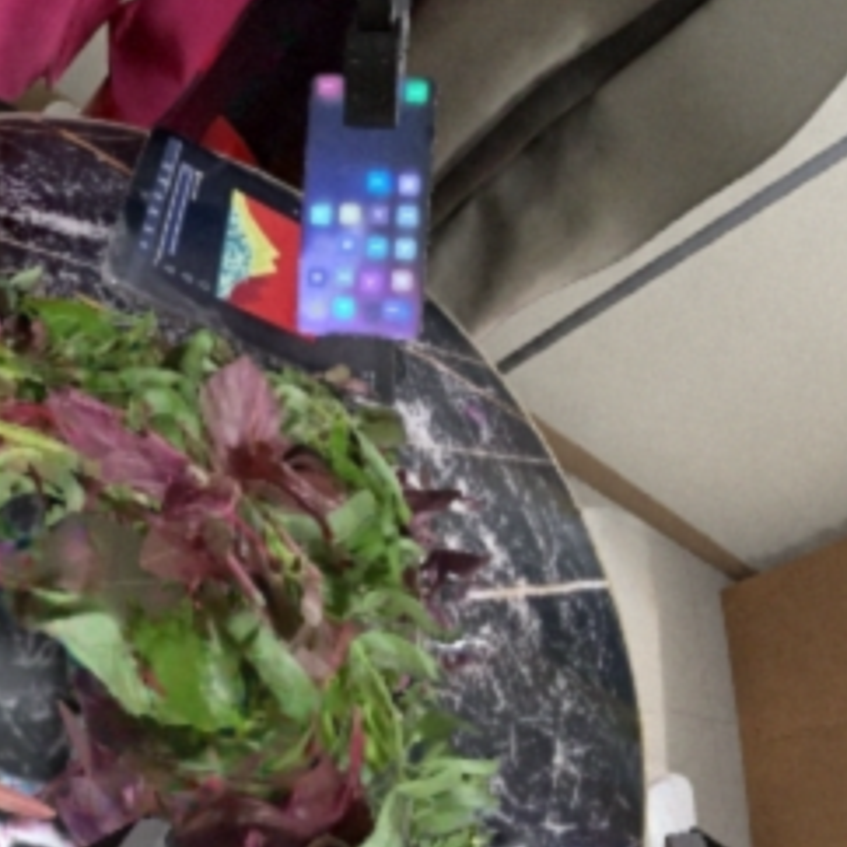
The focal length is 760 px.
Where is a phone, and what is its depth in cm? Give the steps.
Location: (365, 180)
Edge pixels: (301, 201), (429, 210)
Span in the image = sqrt((429 - 301)**2 + (210 - 201)**2) = 128 px
Real span ~ 6.7 cm
Distance from the camera = focal length * real span / span in the image = 760 * 6.7 / 128 = 39.8 cm
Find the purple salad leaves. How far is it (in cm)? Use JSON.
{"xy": [148, 460], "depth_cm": 35.2}
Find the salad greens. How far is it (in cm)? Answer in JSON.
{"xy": [131, 376], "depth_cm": 36.3}
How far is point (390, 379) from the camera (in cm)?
59.1
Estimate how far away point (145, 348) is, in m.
0.377
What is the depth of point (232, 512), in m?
0.363
